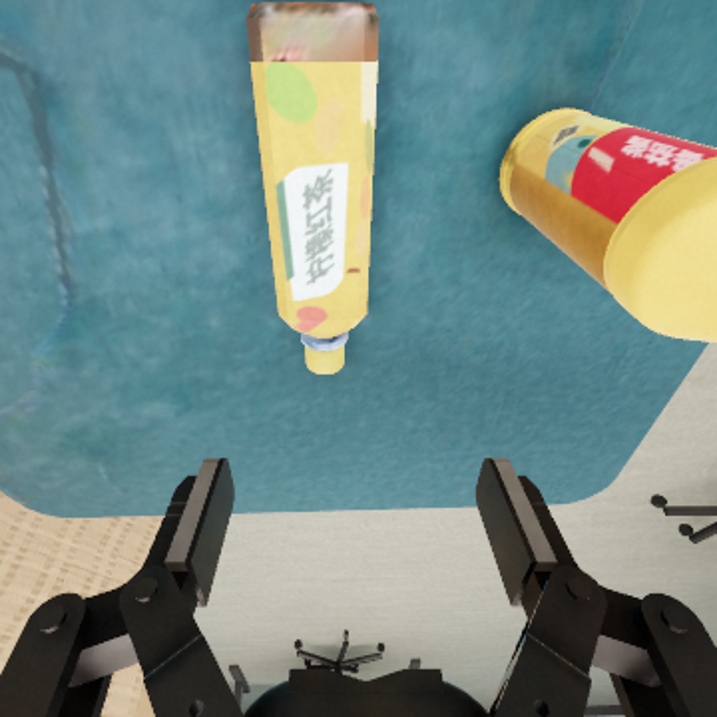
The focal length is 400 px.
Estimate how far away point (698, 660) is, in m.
0.082
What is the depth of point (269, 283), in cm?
29.5
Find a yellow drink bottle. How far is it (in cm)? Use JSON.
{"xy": [331, 168], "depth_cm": 19.6}
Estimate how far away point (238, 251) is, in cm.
28.0
